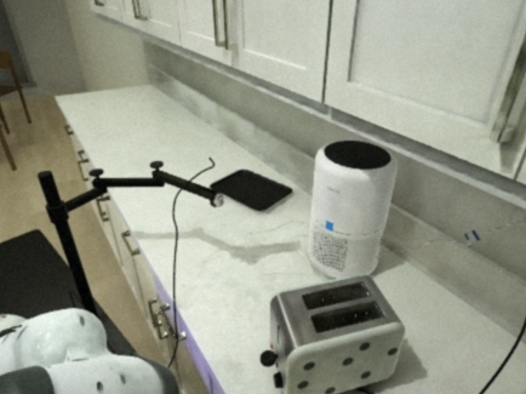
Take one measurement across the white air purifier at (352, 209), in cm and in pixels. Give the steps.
Physical span ≈ 20.6 cm
Opposite edges: (311, 206), (387, 212)
Span in pixels = sqrt((387 - 311)^2 + (212 - 206)^2) = 76 px
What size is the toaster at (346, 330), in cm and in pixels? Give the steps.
Physical span ≈ 28.9 cm
Opposite edges: (260, 356), (397, 315)
Span in pixels = sqrt((397 - 260)^2 + (356 - 315)^2) = 143 px
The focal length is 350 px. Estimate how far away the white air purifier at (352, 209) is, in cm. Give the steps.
Distance from the camera = focal length * physical span / span in pixels = 350 * 20.6 / 76 = 94.9 cm
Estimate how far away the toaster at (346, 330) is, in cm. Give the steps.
Distance from the camera = focal length * physical span / span in pixels = 350 * 28.9 / 143 = 70.7 cm
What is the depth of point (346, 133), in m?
1.202
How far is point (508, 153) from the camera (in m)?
0.476
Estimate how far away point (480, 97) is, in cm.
49.3
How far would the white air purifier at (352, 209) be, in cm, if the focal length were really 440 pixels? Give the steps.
Distance from the camera = focal length * physical span / span in pixels = 440 * 20.6 / 76 = 119.3 cm
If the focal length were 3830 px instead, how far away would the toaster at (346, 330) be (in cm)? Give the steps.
Distance from the camera = focal length * physical span / span in pixels = 3830 * 28.9 / 143 = 774.0 cm
